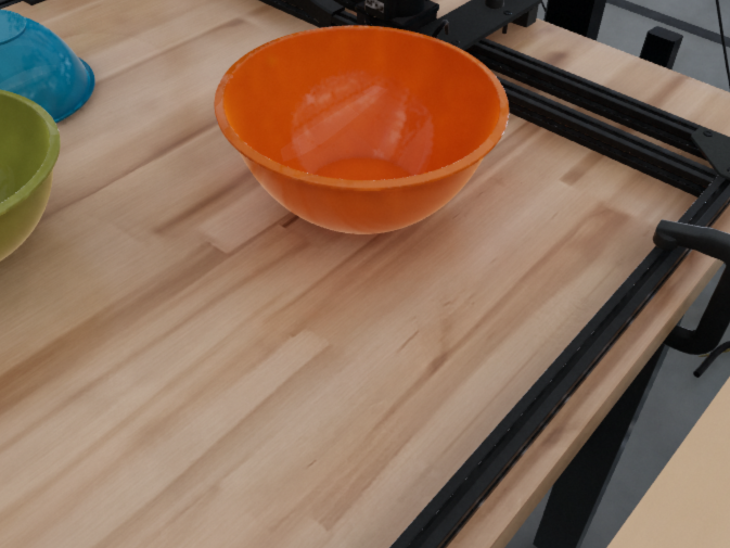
> Tell me which of the spot at pixel column 516, row 495 and the orange bowl near column 417, row 111 sits nearer to the lens. Answer in a sentence.
It looks like the spot at pixel column 516, row 495 is nearer.
> depth from camera for the spot at pixel column 701, row 294
Answer in a sentence.
The spot at pixel column 701, row 294 sits about 71.5 in away.
> Work out how much farther the spot at pixel column 103, row 94 lies from the camera than the spot at pixel column 410, row 213 does. Tell me briefly.
Around 8.0 in, I think.
> the depth at the spot at pixel column 698, row 188? Answer in a sentence.
That's 26.6 in.
